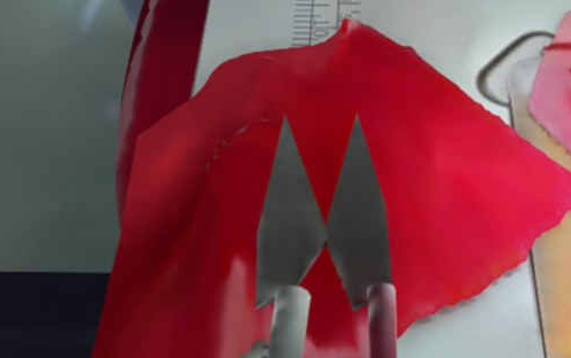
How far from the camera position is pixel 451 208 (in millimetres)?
222

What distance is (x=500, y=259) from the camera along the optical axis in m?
0.211

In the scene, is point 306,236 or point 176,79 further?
point 176,79

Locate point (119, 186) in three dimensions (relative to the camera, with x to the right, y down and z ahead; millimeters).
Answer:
(-118, 5, 515)

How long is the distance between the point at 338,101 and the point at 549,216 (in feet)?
0.272

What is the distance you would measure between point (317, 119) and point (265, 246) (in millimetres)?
121

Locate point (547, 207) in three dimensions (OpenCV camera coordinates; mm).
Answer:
(85, 9, 220)

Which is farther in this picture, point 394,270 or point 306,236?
point 394,270

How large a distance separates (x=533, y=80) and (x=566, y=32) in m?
0.030

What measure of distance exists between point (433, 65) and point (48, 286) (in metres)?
0.685

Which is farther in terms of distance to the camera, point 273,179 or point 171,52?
point 171,52

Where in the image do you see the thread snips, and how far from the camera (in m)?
(364, 216), 0.131 m

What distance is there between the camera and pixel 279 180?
13.8cm

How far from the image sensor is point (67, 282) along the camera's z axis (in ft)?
2.752

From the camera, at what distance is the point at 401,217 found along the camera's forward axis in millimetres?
222

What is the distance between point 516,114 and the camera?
9.57 inches

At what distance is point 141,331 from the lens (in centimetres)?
21.0

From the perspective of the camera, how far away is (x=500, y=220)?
218mm
